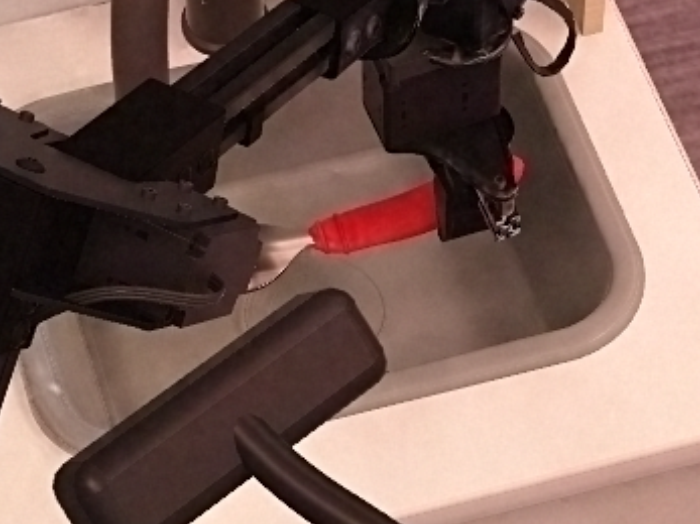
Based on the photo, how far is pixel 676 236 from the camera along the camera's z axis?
1308mm

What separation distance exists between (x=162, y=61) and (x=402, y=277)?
0.687 feet

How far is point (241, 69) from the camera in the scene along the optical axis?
1.04m

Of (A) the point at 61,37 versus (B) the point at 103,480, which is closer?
(B) the point at 103,480

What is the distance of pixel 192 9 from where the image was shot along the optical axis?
1354 mm

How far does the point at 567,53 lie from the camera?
4.002 feet

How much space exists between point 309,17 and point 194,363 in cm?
31.1

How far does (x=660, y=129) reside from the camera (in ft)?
4.40

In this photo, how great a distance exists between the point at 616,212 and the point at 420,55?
0.14 metres

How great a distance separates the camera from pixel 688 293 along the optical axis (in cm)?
129.1

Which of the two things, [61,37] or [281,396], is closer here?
[281,396]

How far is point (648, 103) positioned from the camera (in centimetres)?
135.0

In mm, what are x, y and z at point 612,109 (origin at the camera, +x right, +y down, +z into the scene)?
(106, -62, 1348)

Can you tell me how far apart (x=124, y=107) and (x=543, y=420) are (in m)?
0.32

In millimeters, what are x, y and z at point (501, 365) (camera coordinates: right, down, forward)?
(57, 39, 1264)

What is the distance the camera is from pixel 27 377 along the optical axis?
1.26 m

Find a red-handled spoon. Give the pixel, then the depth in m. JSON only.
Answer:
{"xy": [376, 220], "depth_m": 1.283}
